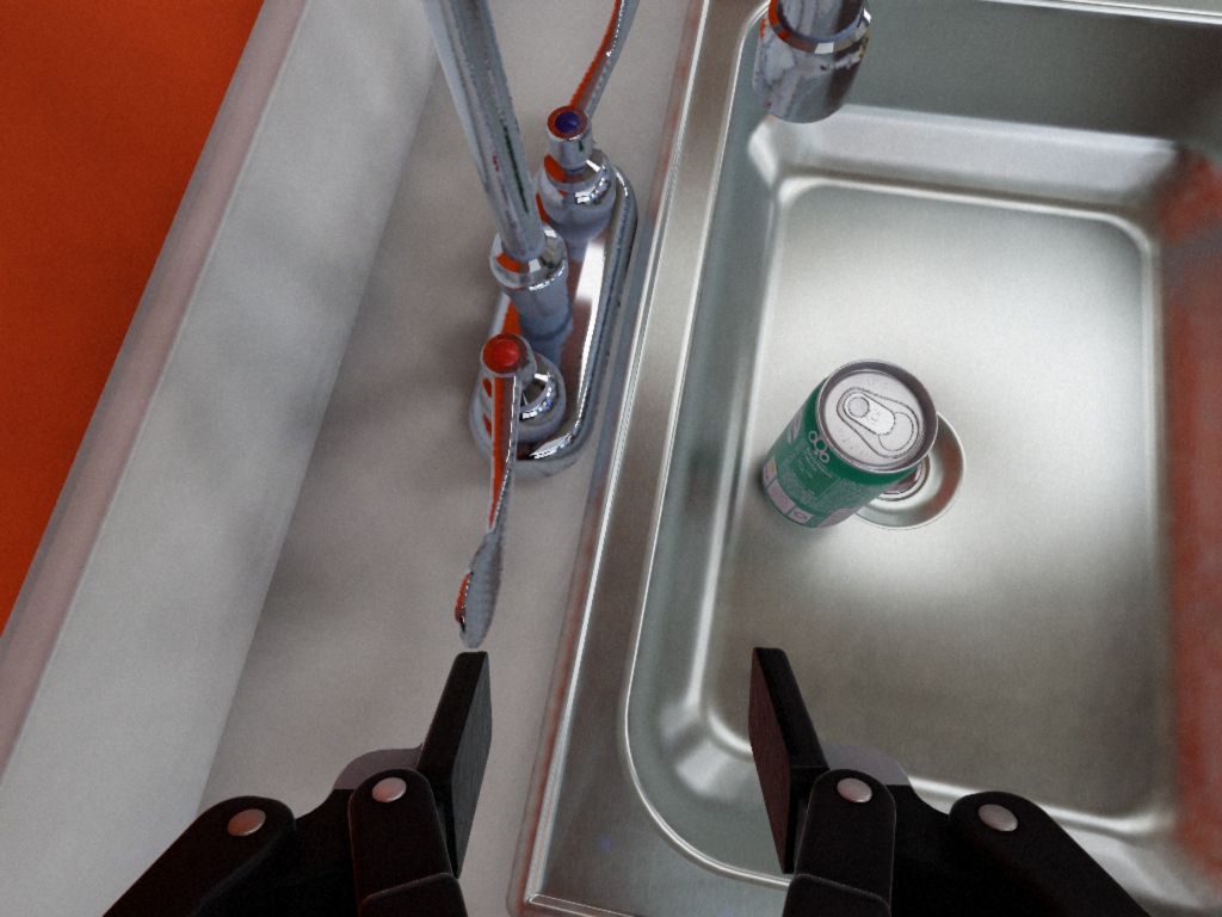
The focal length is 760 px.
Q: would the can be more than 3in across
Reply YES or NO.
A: NO
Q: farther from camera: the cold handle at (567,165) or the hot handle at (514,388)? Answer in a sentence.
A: As for the cold handle at (567,165) and the hot handle at (514,388), the farther away is the cold handle.
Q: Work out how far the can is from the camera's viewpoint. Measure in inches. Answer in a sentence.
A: The image puts the can at a depth of 13.1in.
